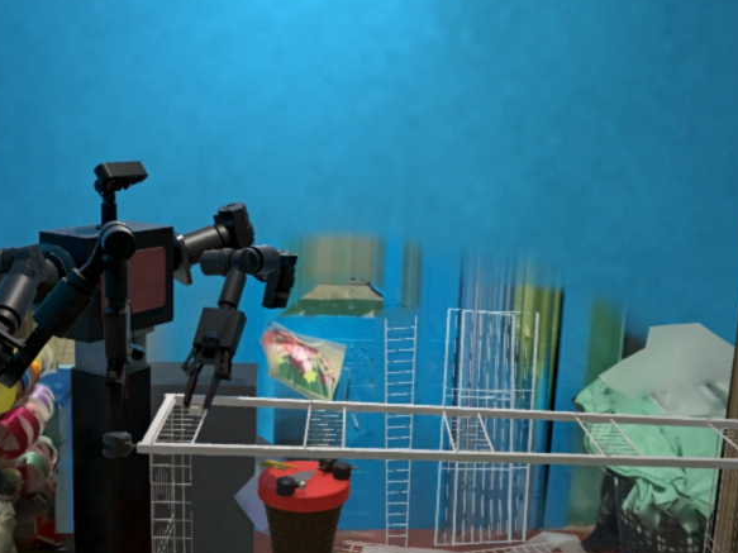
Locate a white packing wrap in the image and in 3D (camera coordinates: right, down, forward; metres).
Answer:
(544, 537), at (0.627, 0.929, 3.328)

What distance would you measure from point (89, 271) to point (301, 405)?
1.869ft

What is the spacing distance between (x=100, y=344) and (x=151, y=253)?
0.271 m

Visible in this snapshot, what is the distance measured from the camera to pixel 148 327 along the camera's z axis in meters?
2.508

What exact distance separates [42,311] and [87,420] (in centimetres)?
80.2

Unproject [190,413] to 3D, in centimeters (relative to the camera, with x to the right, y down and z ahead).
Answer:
(-37.8, 28.9, 198.0)

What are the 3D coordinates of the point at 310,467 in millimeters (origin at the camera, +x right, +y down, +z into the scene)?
(-169, 555, 2714)

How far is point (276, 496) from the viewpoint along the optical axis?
253.4cm

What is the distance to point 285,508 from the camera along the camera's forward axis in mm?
2527

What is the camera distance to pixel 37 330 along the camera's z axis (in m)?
1.759

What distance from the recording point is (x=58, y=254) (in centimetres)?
225.3

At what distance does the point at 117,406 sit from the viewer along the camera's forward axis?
1849mm

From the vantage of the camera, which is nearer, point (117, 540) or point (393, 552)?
point (117, 540)

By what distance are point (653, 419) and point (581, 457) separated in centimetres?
34.6

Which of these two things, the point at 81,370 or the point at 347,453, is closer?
the point at 347,453

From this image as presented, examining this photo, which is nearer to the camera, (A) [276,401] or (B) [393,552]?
(A) [276,401]

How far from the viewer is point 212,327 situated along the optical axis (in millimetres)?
2063

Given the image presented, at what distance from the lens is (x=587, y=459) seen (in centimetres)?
182.9
